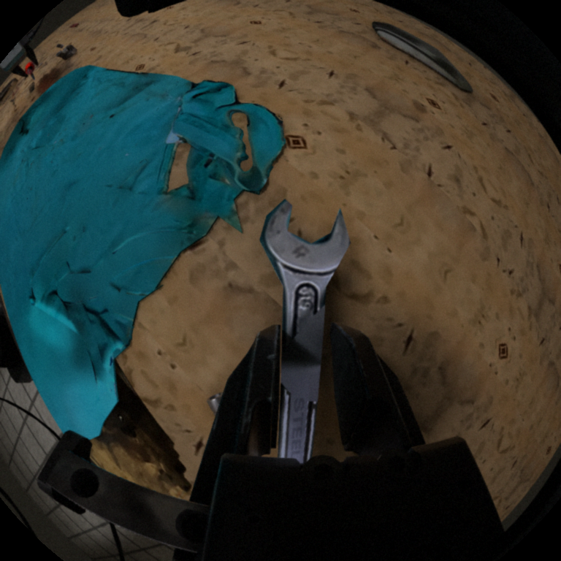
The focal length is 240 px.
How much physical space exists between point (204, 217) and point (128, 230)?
59mm

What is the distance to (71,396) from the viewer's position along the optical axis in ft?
0.433

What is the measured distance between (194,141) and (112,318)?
13.8cm

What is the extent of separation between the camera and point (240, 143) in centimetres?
15.0

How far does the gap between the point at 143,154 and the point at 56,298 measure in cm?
13.8

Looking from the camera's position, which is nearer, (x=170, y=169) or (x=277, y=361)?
(x=277, y=361)

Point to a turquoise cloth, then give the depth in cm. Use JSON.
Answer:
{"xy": [108, 185], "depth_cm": 15.0}

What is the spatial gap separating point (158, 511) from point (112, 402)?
16.2cm

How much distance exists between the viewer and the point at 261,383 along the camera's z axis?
56mm

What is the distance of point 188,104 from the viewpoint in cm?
14.9

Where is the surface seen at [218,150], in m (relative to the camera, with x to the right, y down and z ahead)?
(-0.043, -0.091, 0.149)

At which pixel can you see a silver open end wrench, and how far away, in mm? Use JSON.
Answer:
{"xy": [297, 256], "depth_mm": 105}

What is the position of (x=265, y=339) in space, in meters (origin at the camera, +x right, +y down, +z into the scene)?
(-0.005, 0.018, 0.075)

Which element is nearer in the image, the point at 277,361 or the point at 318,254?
the point at 277,361

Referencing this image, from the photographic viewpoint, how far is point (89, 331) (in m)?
0.138

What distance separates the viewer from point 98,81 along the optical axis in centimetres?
17.1

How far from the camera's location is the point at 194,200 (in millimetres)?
147

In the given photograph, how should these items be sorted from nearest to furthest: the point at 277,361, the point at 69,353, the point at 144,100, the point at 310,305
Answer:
the point at 277,361 → the point at 310,305 → the point at 69,353 → the point at 144,100

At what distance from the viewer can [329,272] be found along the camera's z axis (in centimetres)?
10.4
